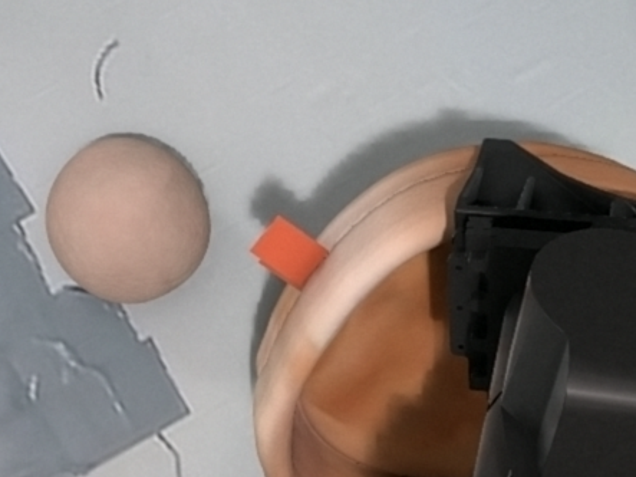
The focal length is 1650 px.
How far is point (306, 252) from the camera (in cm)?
69.8
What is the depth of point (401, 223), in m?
0.667
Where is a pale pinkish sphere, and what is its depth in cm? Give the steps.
Position in the image: (111, 234)
Edges: (80, 150), (173, 290)
Apparent span = sqrt((173 - 80)^2 + (290 - 150)^2) = 168 px
Actual span ≈ 8.7 cm
Distance = focal length * actual span / apparent span = 1650 * 8.7 / 168 = 85.4 cm
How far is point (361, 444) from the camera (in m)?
0.790
